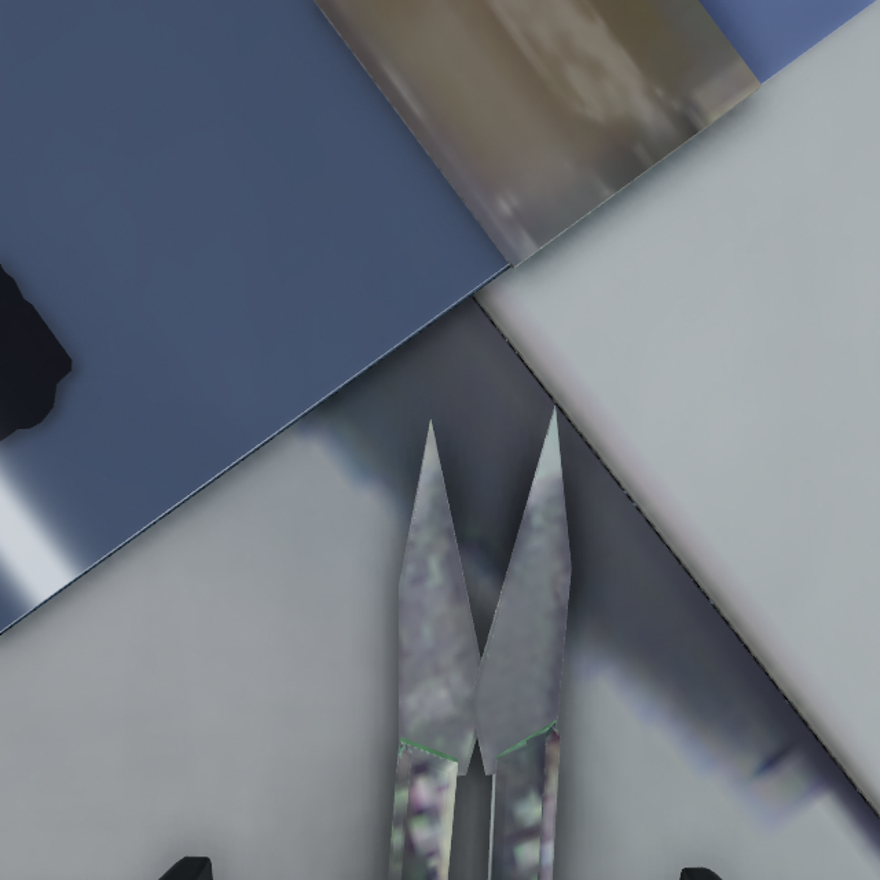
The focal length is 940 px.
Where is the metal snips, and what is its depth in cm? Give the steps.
Pixel: (431, 739)
Opposite edges: (398, 640), (563, 646)
Apparent size = √((563 − 398)² + (646 − 640)²) = 165 px
Actual size ≈ 1.9 cm
Depth = focal length × actual size / apparent size = 940 × 1.9 / 165 = 10.8 cm
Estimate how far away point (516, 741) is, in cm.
11.0
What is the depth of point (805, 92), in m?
0.119
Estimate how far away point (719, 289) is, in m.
0.118
